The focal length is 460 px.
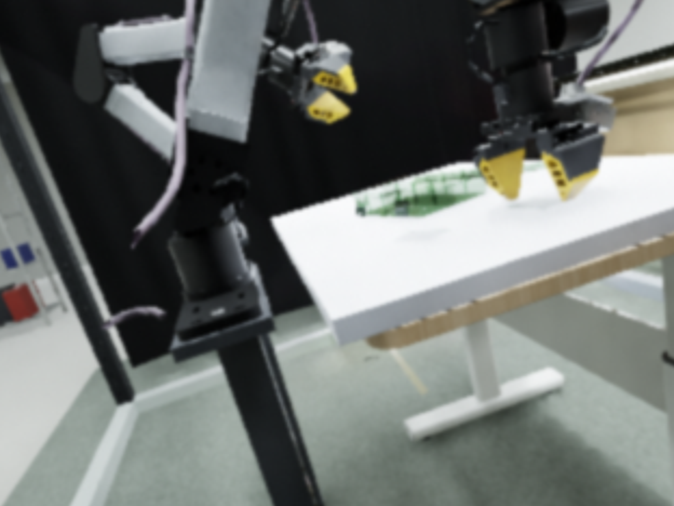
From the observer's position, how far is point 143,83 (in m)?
1.783

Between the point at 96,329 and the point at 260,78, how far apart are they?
1.168 meters

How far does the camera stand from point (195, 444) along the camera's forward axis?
4.616 ft

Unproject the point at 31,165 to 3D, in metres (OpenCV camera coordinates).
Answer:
(-1.027, -0.286, 1.489)

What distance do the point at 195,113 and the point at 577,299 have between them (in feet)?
2.319

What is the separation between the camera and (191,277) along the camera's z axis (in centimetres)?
40.7

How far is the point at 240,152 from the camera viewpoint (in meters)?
0.397

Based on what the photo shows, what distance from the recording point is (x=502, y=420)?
1174mm

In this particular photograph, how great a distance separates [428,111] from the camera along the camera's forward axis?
202.0 cm

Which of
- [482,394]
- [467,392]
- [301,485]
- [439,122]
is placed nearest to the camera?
[301,485]

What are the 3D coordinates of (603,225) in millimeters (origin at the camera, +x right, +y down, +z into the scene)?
(231, -22, 413)

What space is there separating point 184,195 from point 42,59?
1.732m

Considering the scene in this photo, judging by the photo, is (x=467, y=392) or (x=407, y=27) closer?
(x=467, y=392)

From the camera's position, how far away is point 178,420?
1583 mm

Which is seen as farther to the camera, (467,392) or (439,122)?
(439,122)

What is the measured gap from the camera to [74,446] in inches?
62.34

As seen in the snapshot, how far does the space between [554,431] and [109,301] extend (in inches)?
65.47
